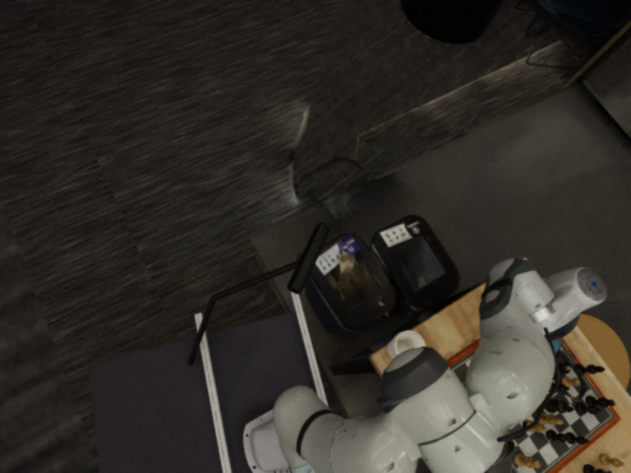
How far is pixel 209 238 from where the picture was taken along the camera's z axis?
2196 mm

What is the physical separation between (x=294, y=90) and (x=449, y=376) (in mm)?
2355

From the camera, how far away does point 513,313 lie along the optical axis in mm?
669

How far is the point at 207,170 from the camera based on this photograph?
2.33 m

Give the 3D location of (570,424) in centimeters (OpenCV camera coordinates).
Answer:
(69.5, 51.1, 108.0)

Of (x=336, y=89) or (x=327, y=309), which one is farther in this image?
(x=336, y=89)

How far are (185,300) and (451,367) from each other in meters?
1.44

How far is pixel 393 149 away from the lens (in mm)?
2521

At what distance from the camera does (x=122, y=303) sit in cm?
203.2

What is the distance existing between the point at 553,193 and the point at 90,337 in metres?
2.80

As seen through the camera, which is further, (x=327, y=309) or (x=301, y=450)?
(x=327, y=309)

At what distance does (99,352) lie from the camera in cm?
194.3

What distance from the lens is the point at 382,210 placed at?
236.6 centimetres

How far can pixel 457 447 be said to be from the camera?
0.53 metres

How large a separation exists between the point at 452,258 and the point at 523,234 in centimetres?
50.1

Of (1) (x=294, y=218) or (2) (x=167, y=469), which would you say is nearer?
(2) (x=167, y=469)

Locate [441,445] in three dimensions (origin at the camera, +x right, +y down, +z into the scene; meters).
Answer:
(0.169, 0.281, 0.532)
